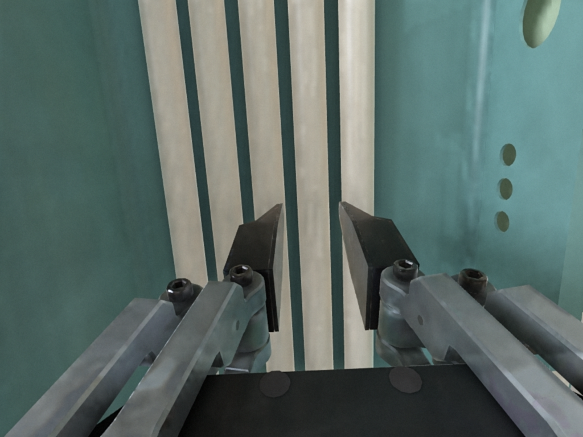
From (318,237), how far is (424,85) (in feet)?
0.30

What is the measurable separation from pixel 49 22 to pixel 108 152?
56 mm

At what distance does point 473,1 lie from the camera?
151 millimetres

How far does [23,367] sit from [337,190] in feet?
0.49

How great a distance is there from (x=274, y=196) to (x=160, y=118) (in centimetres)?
6.3

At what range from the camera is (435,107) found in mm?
163

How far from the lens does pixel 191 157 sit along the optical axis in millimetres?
160

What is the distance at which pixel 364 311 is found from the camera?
0.291 feet

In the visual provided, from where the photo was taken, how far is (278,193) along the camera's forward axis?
0.520ft

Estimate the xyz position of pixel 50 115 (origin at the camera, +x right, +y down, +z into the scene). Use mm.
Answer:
(-97, -41, 133)

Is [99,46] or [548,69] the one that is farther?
[99,46]

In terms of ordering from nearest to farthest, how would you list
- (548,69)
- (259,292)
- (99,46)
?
(259,292) < (548,69) < (99,46)

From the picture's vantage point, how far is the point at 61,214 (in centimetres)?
13.8

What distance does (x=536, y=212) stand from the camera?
0.13 meters

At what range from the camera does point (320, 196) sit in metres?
0.16

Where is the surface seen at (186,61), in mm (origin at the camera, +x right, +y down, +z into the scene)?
(-52, -77, 162)
